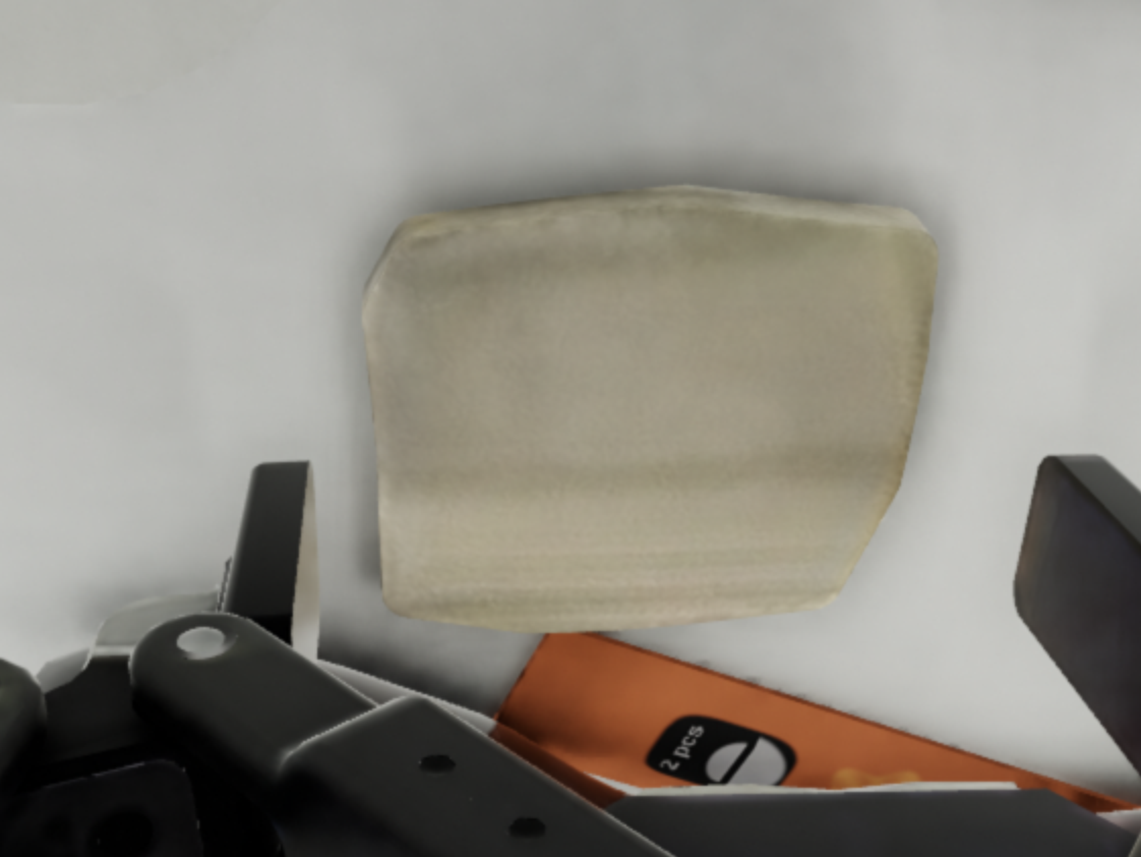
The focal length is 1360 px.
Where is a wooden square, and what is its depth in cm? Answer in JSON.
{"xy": [560, 351], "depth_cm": 16.9}
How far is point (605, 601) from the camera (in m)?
0.192
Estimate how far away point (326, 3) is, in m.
0.151
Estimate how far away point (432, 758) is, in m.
0.094
